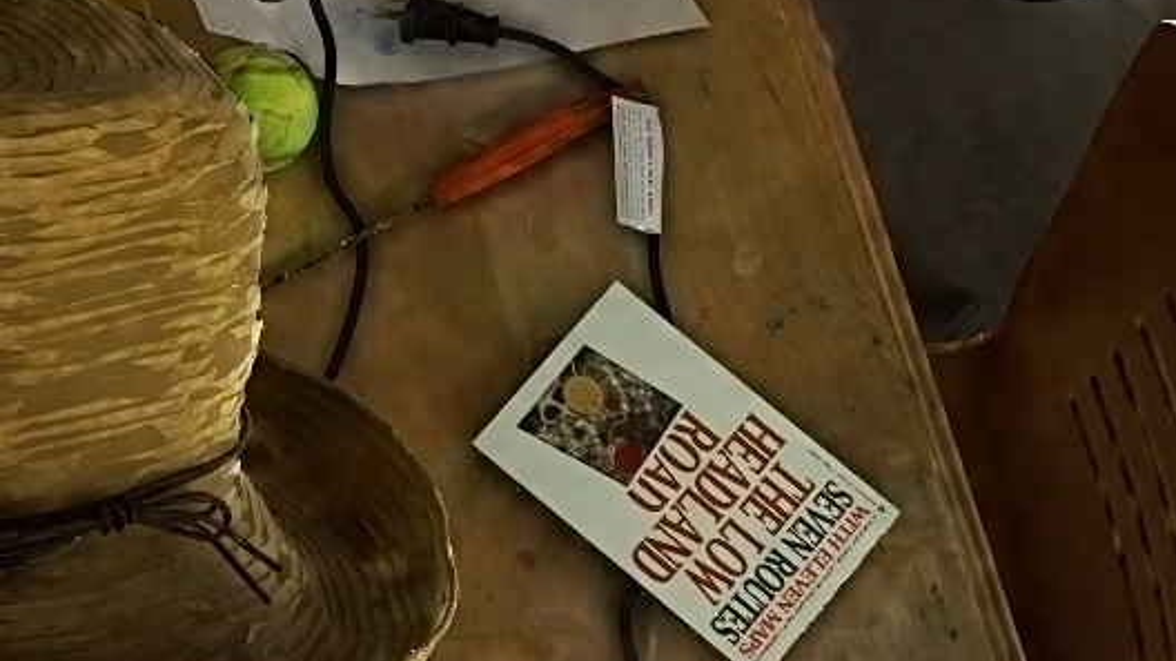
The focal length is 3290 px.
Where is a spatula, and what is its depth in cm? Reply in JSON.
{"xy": [493, 165], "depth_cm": 160.2}
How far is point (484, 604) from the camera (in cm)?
154.8
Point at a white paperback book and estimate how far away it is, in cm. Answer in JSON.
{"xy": [638, 477], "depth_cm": 154.6}
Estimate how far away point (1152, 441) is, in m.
1.74
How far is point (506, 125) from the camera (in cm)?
162.4
